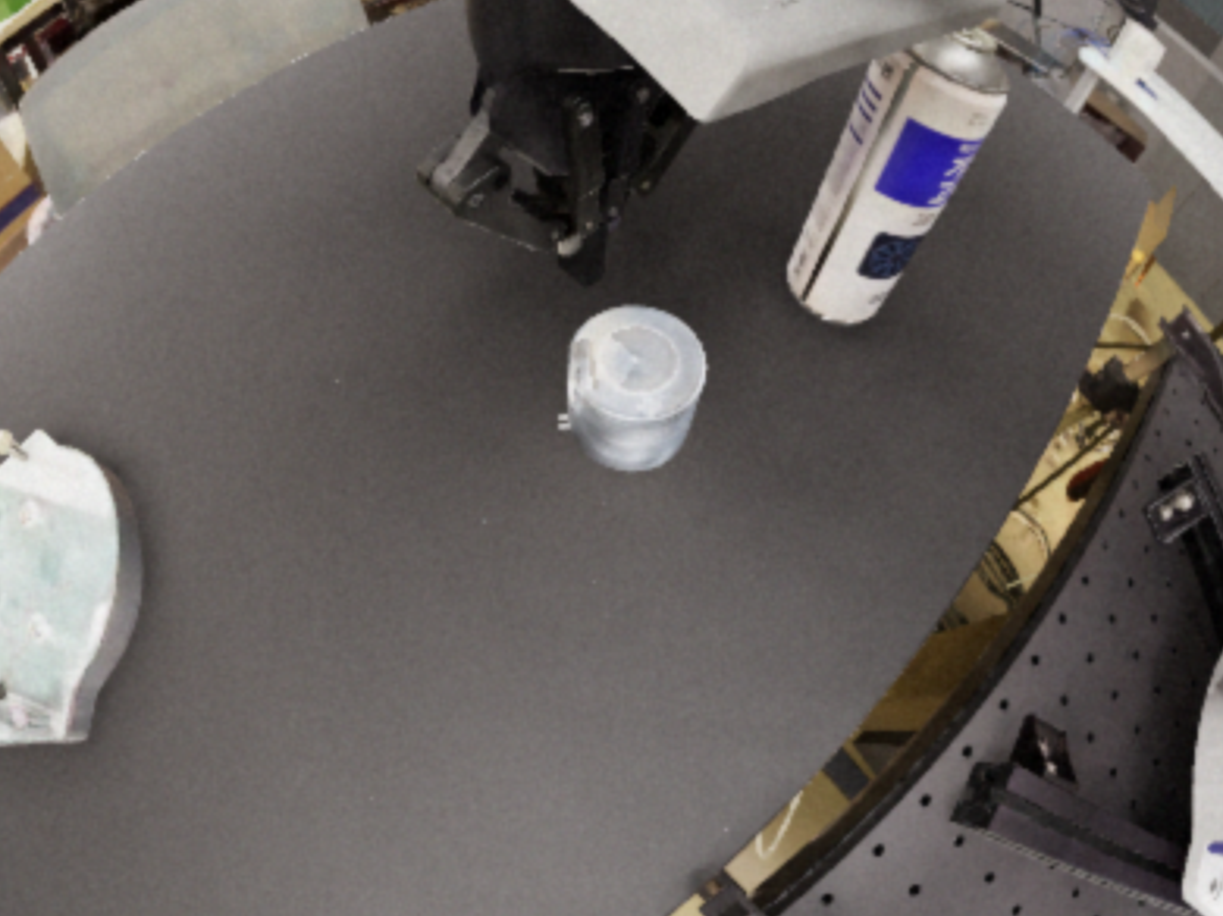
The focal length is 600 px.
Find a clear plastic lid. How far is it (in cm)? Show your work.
Pixel: (631, 349)
Edge pixels: (620, 470), (647, 307)
Size in the image = √((647 - 620)² + (470 - 307)²) = 165 px
Physical size ≈ 7.4 cm
Depth = focal length · physical size / size in the image = 600 · 7.4 / 165 = 26.9 cm
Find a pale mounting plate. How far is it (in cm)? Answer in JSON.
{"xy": [20, 638], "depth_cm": 19.0}
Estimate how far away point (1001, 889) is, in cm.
18.7
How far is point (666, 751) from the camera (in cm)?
22.8
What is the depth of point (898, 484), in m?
0.29
